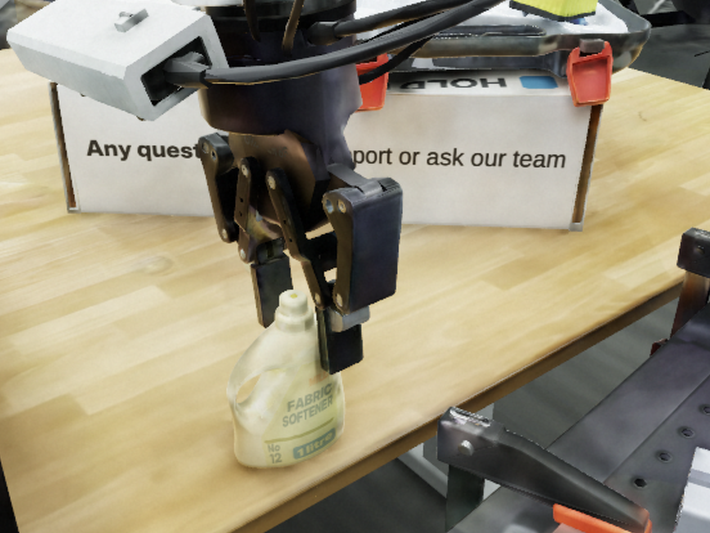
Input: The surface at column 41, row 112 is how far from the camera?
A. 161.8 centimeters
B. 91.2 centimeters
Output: B
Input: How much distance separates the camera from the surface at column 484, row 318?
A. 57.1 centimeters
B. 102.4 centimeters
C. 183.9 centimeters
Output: A
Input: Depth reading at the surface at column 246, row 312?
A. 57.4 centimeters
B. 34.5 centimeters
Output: A
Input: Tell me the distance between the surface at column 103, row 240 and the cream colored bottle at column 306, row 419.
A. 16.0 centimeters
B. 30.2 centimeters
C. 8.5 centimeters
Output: B
